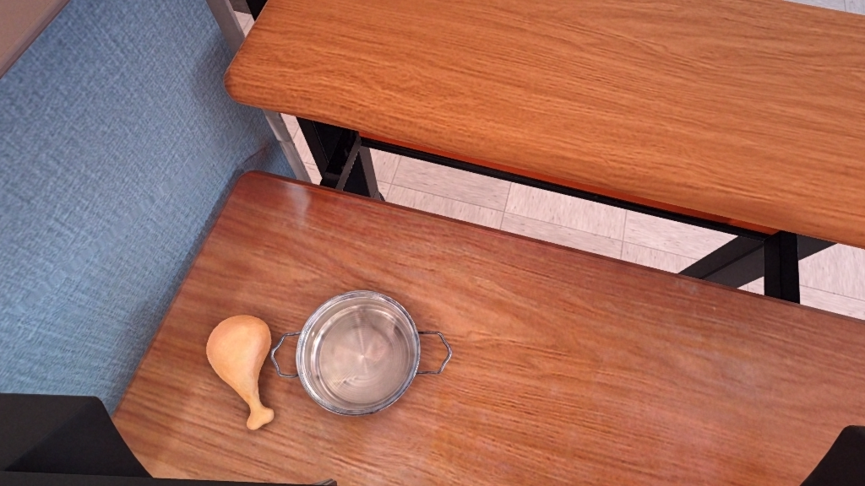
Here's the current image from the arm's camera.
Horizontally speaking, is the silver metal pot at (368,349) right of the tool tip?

No

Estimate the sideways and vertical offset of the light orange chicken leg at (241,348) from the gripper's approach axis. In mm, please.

The sideways and vertical offset from the gripper's axis to the light orange chicken leg at (241,348) is 167 mm left and 72 mm down.

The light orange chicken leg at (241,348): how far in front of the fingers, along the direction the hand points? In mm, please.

187 mm along the approach axis.

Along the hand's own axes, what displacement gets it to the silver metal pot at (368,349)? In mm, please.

In the tool frame, the offset from the fingertips to the silver metal pot at (368,349) is 71 mm left, 91 mm down and 219 mm forward.

